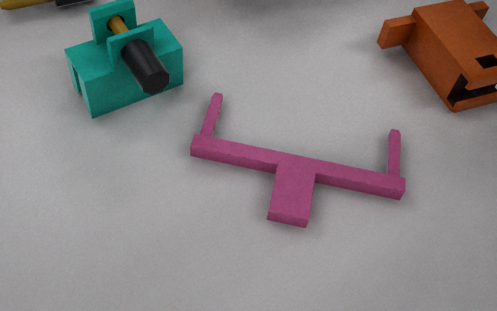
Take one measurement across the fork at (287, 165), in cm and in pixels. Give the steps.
Actual size: about 12.4 cm
Endpoints: (190, 145), (405, 190)
Size in pixels = sqrt((405 - 190)^2 + (190 - 145)^2) = 220 px
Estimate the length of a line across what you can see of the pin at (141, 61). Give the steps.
Actual size: about 3.2 cm
Endpoints: (127, 41), (162, 90)
Size in pixels = sqrt((162 - 127)^2 + (90 - 41)^2) = 60 px
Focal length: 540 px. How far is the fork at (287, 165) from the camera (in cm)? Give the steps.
Distance = focal length * actual size / size in pixels = 540 * 12.4 / 220 = 30.4 cm
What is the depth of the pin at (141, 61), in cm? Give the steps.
Distance = focal length * actual size / size in pixels = 540 * 3.2 / 60 = 28.8 cm
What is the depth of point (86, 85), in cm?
30.1
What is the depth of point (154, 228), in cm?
28.6
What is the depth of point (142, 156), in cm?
31.2
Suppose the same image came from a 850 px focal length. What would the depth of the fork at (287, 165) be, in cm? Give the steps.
Distance = focal length * actual size / size in pixels = 850 * 12.4 / 220 = 47.9 cm
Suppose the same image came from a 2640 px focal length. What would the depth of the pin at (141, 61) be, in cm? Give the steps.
Distance = focal length * actual size / size in pixels = 2640 * 3.2 / 60 = 140.8 cm
